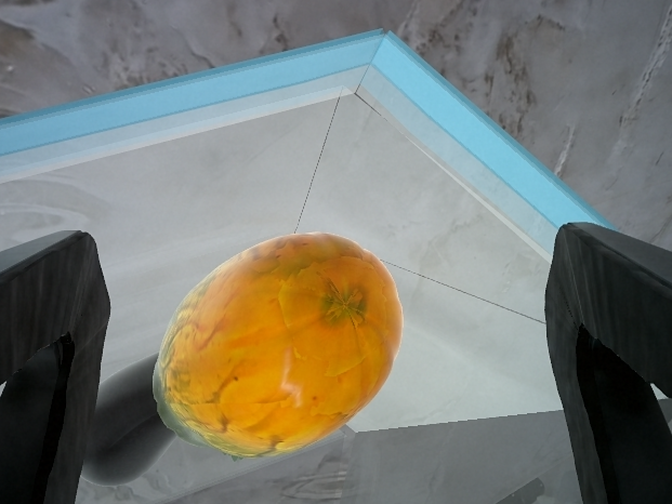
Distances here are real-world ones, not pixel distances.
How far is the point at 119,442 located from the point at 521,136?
234mm

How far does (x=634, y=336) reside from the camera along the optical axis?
0.235ft

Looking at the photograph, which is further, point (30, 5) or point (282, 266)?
point (30, 5)

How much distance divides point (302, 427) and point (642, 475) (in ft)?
0.255

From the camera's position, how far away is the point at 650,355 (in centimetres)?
6.8

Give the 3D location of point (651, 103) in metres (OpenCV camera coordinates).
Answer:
(0.165, -0.078, 0.410)

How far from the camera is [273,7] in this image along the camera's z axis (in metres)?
0.302

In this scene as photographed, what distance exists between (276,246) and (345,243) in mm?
14

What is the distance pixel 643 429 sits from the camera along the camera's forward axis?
84mm

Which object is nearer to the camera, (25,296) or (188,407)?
(25,296)

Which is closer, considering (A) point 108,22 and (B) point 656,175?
(A) point 108,22

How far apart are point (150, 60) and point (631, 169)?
10.73 inches

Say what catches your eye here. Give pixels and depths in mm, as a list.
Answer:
- orange yellow pumpkin (285,354): 140 mm

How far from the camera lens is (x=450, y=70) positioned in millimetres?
350

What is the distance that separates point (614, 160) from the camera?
42.6cm

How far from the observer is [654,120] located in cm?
41.8

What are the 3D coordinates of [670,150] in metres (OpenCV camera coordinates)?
(0.186, -0.056, 0.438)

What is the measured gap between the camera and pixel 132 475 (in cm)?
34.8
